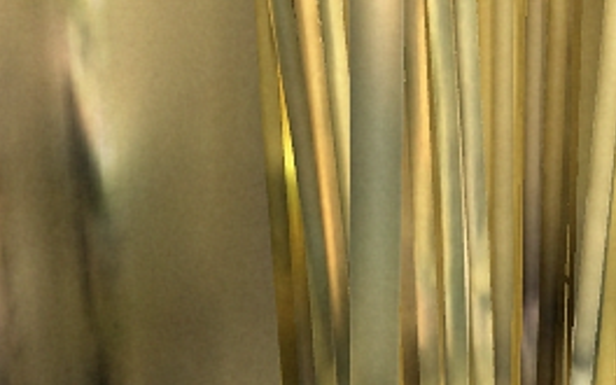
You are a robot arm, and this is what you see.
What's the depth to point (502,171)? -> 19.7 cm
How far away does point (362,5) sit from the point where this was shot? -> 6.9 cm
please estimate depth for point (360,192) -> 7.4 cm
